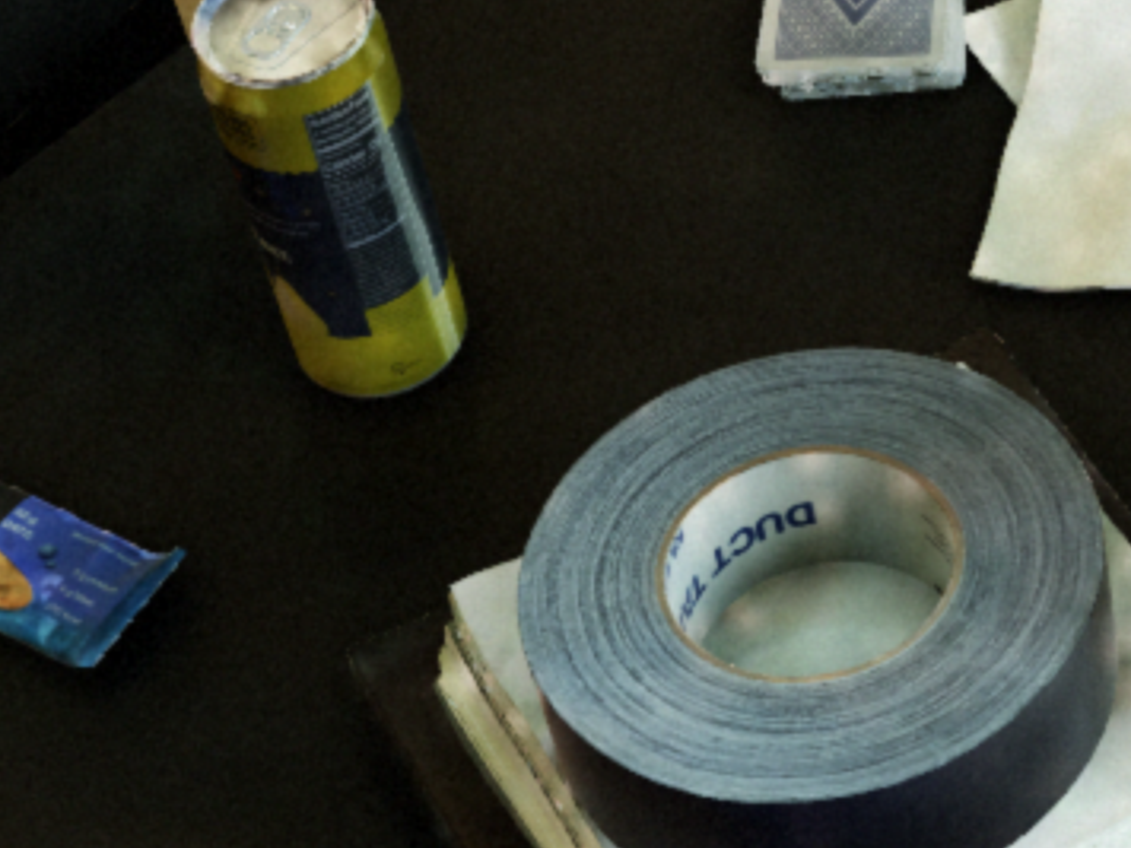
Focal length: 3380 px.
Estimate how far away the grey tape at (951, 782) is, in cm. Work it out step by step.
True size ≈ 15.0 cm
Opposite edges: (530, 669), (1111, 586)
Size in pixels = sqrt((1111 - 530)^2 + (669 - 586)^2) = 587 px
Distance = focal length * true size / size in pixels = 3380 * 15.0 / 587 = 86.4 cm
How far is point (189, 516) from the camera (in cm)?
106.0
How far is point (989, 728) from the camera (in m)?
0.84
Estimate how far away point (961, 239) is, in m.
1.11
